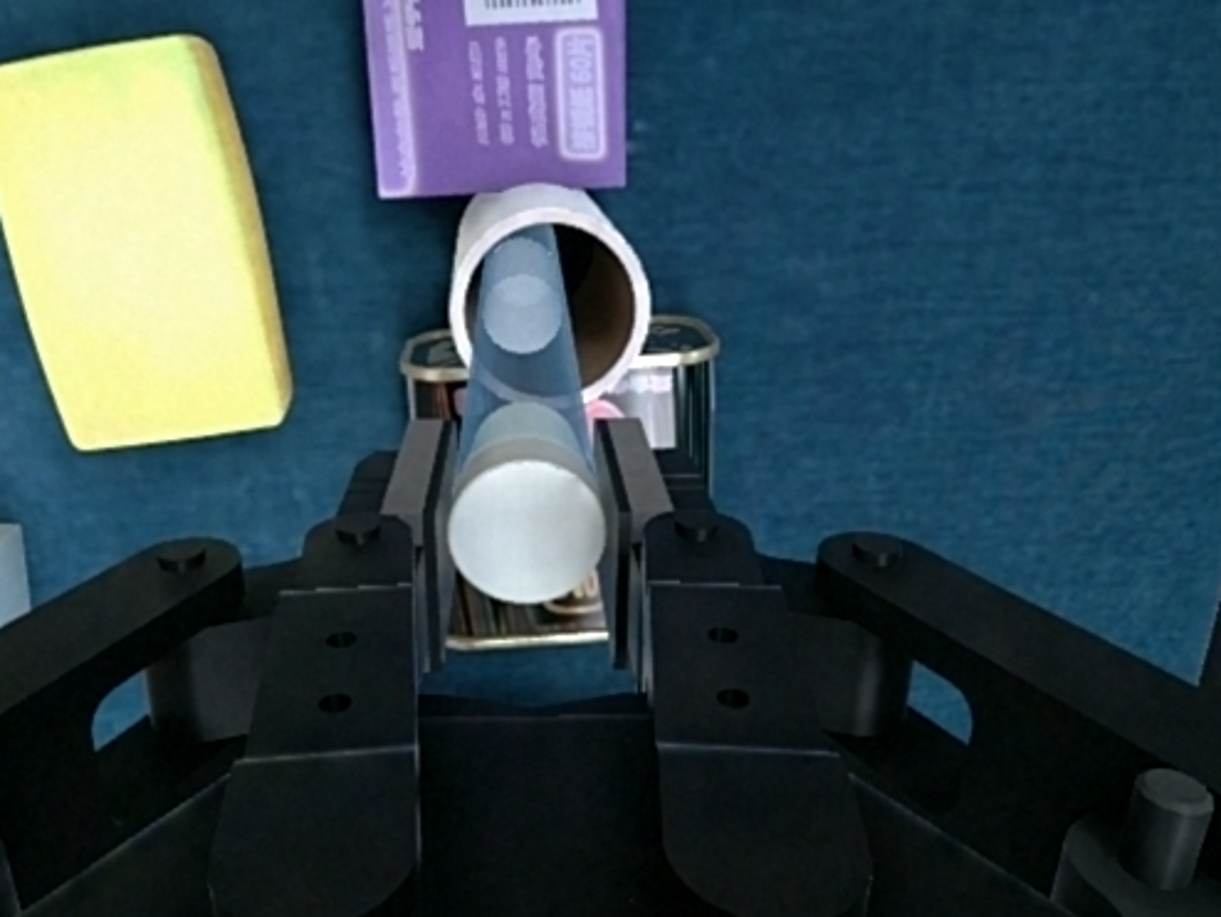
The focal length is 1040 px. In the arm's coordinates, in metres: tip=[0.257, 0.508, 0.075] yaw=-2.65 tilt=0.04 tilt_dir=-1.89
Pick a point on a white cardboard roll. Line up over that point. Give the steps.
White cardboard roll: pixel (624, 295)
Going straight down, the gripper lands at: (523, 472)
Gap right in the image ≈ 0.030 m
Gap up in the image ≈ 0.007 m
Image right, in the arm's axes = (cos(yaw), sin(yaw)) = (cos(-2.65), sin(-2.65)) = (-0.882, -0.472)
Image up, in the arm's axes = (-sin(yaw), cos(yaw)) = (0.472, -0.882)
Move = gap right × image right + gap up × image up = 0.030 × (-0.882, -0.472) + 0.007 × (0.472, -0.882) = (-0.023, -0.020) m
New position = tip + move = (0.257, 0.508) + (-0.023, -0.020) = (0.234, 0.488) m
Length of the move = √((-0.023)² + (-0.020)²) = 0.030 m
Lined up before the move (within 0.02 m)? 0.030 ≥ 0.02, so no
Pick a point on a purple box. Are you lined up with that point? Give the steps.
Purple box: pixel (502, 70)
Going straight down, the gripper lands at: (523, 472)
Gap right in the image ≈ 0.000 m
Gap up in the image ≈ 0.059 m
Image right, in the arm's axes = (cos(yaw), sin(yaw)) = (cos(-2.65), sin(-2.65)) = (-0.882, -0.472)
Image up, in the arm's axes = (-sin(yaw), cos(yaw)) = (0.472, -0.882)
Move = gap right × image right + gap up × image up = 0.000 × (-0.882, -0.472) + 0.059 × (0.472, -0.882) = (0.028, -0.052) m
New position = tip + move = (0.257, 0.508) + (0.028, -0.052) = (0.285, 0.456) m
Length of the move = √(0.028² + (-0.052)²) = 0.059 m
Lined up (within 0.02 m)? 0.059 ≥ 0.02, so no
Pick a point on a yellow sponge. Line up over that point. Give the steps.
Yellow sponge: pixel (107, 255)
Going straight down, the gripper lands at: (523, 472)
Gap right in the image ≈ -0.112 m
Gap up in the image ≈ 0.012 m
Image right, in the arm's axes = (cos(yaw), sin(yaw)) = (cos(-2.65), sin(-2.65)) = (-0.882, -0.472)
Image up, in the arm's axes = (-sin(yaw), cos(yaw)) = (0.472, -0.882)
Move = gap right × image right + gap up × image up = -0.112 × (-0.882, -0.472) + 0.012 × (0.472, -0.882) = (0.104, 0.042) m
New position = tip + move = (0.257, 0.508) + (0.104, 0.042) = (0.361, 0.550) m
Length of the move = √(0.104² + 0.042²) = 0.112 m
Lined up before the move (within 0.02 m)? 0.112 ≥ 0.02, so no
